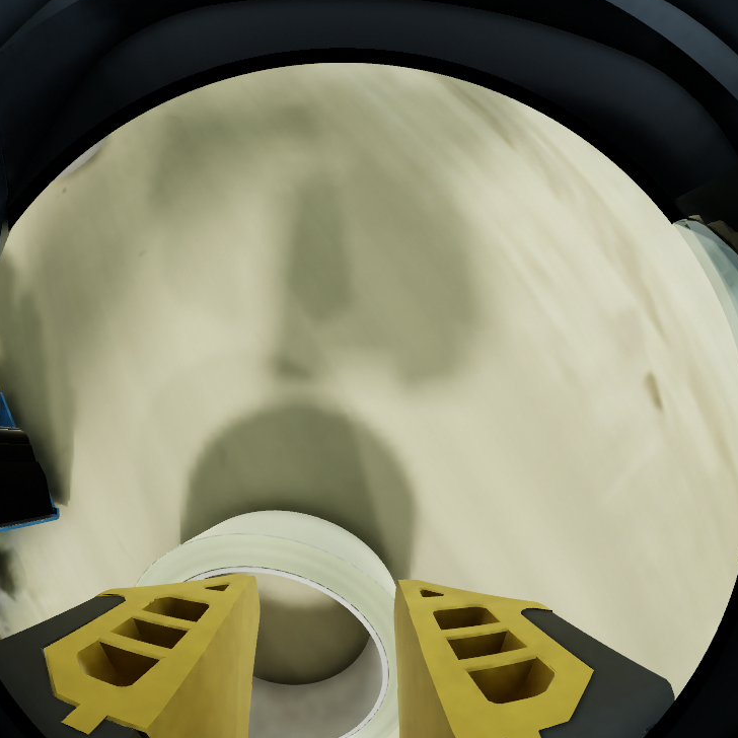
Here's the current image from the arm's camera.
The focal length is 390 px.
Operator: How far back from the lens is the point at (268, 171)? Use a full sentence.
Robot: Measured from the camera, the point at (268, 171) is 189 mm away.
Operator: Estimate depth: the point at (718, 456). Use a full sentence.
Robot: Seen from the camera, the point at (718, 456) lies at a depth of 172 mm.
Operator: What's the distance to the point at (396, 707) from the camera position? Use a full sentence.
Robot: The point at (396, 707) appears at a camera distance of 96 mm.
